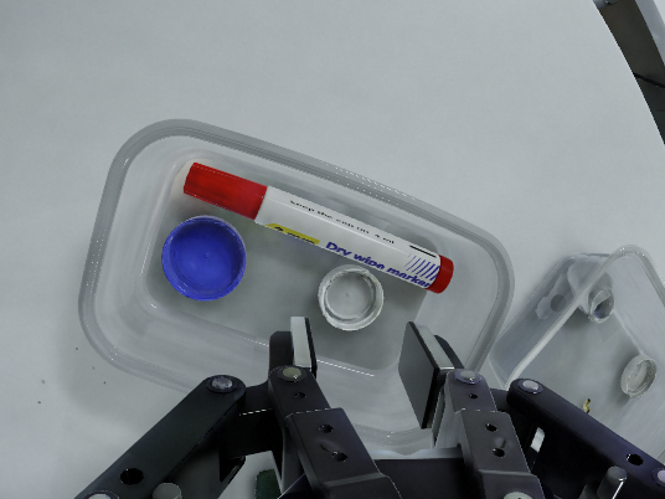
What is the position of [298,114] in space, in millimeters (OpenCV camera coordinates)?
(-16, -65, 219)

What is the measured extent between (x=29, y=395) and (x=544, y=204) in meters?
0.32

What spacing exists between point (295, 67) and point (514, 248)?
151 mm

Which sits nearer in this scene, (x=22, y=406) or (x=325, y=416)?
(x=325, y=416)

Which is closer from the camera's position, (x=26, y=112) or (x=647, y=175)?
(x=26, y=112)

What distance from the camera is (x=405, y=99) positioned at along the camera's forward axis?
22.4cm

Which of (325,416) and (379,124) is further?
(379,124)

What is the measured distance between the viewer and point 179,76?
206mm

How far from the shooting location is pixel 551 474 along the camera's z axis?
104 millimetres

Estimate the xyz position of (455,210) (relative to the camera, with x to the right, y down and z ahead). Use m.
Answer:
(0.065, -0.021, 0.240)

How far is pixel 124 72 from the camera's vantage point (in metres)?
0.20

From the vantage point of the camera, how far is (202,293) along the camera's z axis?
22.3cm

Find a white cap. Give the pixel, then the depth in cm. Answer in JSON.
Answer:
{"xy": [362, 296], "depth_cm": 23.8}

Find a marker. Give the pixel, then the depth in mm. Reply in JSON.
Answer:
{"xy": [402, 255], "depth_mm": 219}

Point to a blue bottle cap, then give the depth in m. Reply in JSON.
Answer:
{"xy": [209, 242], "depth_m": 0.221}

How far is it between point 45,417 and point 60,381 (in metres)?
0.03

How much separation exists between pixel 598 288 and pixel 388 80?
0.17 metres

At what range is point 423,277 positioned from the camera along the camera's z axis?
22.4cm

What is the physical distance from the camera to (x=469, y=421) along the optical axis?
9.5 cm

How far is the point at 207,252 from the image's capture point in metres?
0.22
